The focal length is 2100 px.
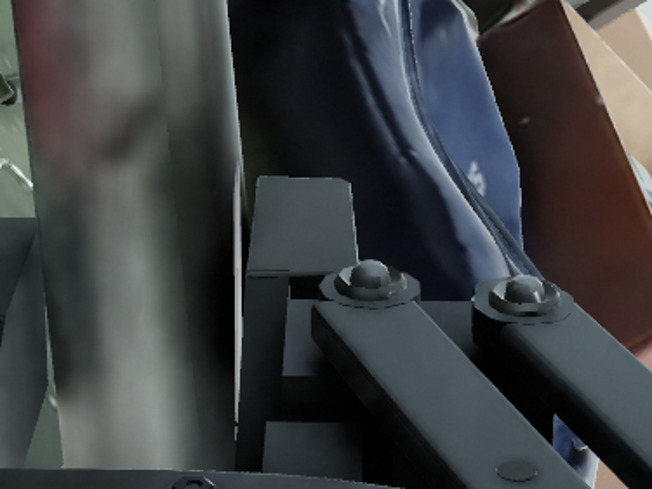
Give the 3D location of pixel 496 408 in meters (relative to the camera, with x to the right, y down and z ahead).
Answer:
(0.010, 0.010, 0.123)

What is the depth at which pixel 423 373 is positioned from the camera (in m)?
0.13

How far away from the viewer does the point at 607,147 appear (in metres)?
0.74

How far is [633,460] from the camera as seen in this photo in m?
0.12

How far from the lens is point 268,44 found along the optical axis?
0.64m

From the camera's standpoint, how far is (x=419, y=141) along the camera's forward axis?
24.46 inches

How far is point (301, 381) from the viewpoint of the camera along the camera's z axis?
0.14 meters

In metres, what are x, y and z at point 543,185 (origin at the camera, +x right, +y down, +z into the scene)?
(0.077, -0.021, 0.747)

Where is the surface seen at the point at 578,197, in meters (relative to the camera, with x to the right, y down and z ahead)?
(0.089, -0.016, 0.737)

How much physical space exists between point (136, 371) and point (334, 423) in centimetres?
3.2

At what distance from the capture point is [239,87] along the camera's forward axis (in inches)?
25.11

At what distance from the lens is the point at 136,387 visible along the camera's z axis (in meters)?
0.16

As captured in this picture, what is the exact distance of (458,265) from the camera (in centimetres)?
58.8

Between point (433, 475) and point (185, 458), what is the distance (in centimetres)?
5.1

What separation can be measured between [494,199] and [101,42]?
59.5 cm

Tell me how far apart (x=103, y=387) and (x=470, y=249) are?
1.421 feet
